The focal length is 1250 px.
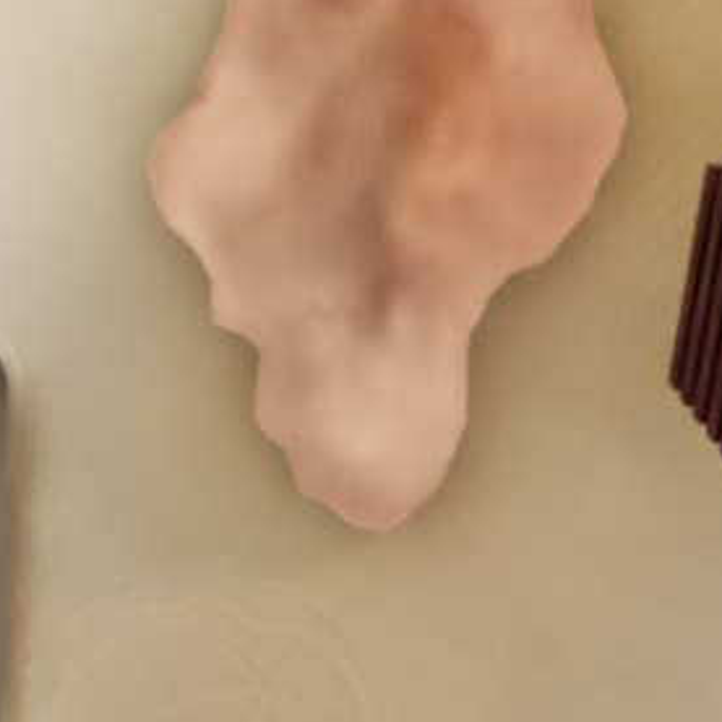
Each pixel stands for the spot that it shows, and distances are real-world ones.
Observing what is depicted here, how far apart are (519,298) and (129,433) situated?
6.1 cm

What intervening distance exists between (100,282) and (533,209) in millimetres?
63

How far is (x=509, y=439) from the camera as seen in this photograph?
0.188 m

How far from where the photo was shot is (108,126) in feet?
0.586

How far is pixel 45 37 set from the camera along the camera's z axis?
177 mm

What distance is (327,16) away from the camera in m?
0.169

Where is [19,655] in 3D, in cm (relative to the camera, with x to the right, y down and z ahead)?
(-5.2, 4.5, 18.6)

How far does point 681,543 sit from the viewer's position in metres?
0.191

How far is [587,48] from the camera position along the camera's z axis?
177 mm

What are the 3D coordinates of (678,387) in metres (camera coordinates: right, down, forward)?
(0.030, 0.003, 0.122)

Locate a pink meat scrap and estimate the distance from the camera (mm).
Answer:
(460, 147), 170 mm

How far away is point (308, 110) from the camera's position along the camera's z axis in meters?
0.171

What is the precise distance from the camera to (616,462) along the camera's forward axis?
0.189 metres

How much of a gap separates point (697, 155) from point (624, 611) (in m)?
0.068
